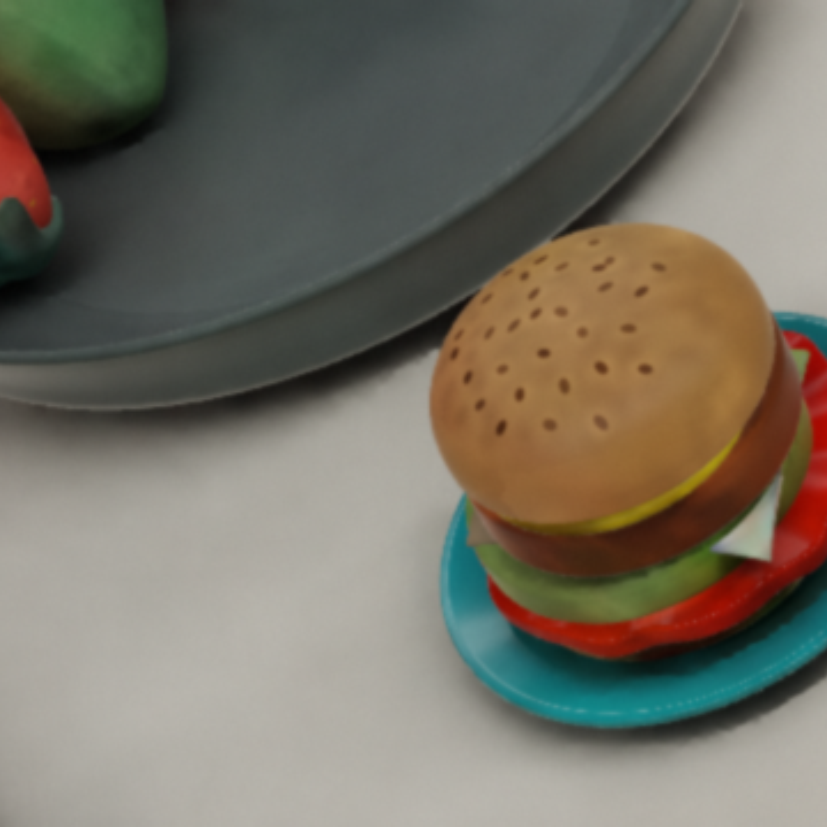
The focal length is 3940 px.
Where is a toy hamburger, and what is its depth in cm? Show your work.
Location: (598, 430)
Edge pixels: (476, 500), (727, 250)
Size in the image = sqrt((727 - 476)^2 + (500 - 250)^2) = 354 px
Physical size: about 6.5 cm
Distance = focal length * physical size / size in the image = 3940 * 6.5 / 354 = 72.3 cm
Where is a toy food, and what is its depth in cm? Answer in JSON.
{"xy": [621, 557], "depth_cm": 71.1}
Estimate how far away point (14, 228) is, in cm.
85.2
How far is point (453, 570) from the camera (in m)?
0.77
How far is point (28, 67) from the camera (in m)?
0.88
